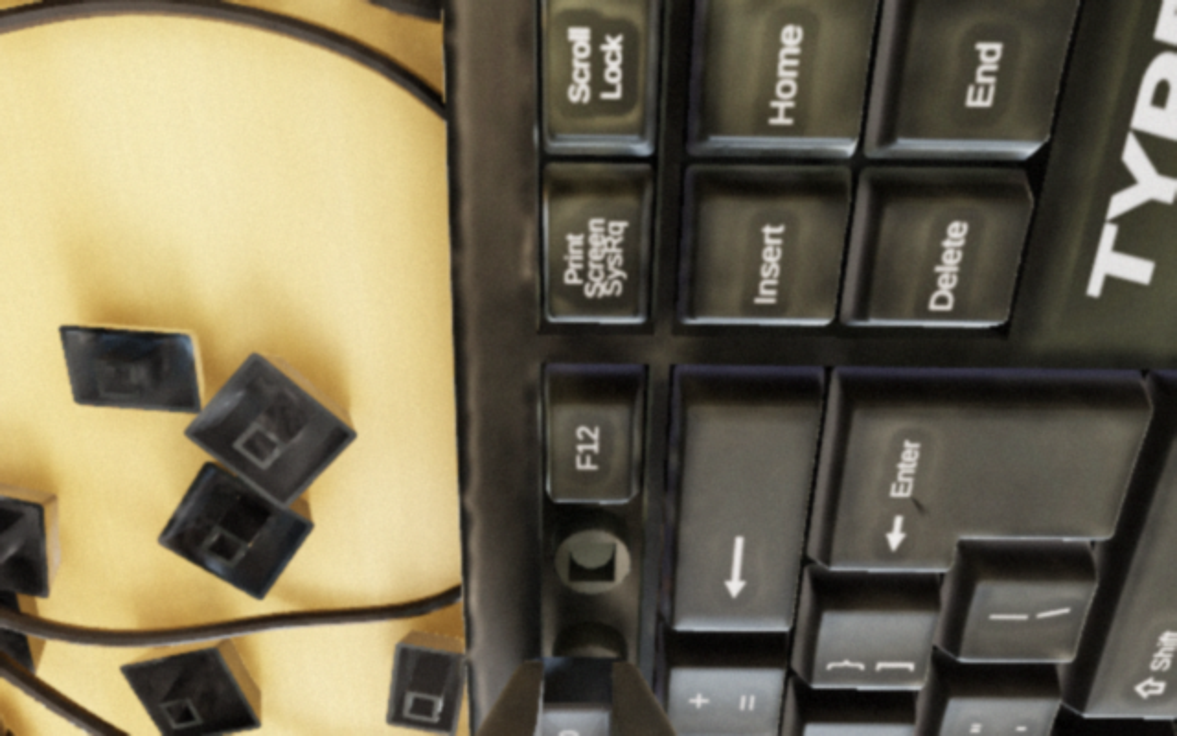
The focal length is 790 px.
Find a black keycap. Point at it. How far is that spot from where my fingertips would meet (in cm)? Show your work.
Where the fingertips would meet: at (577, 698), depth ≈ 10.6 cm
Black keycap: at (440, 668), depth ≈ 12.9 cm
Forward = object depth - fingertip depth = 12.9 - 10.6 = 2.3 cm
Right of the fingertips ≈ -2.3 cm
Down from the fingertips ≈ 0.5 cm
Total distance = sqrt(forward^2 + right^2 + down^2) = sqrt(2.3^2 + (-2.3)^2 + 0.5^2) = 3.3 cm
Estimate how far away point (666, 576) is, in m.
0.102
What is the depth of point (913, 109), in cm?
7.7
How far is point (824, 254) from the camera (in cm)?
8.3
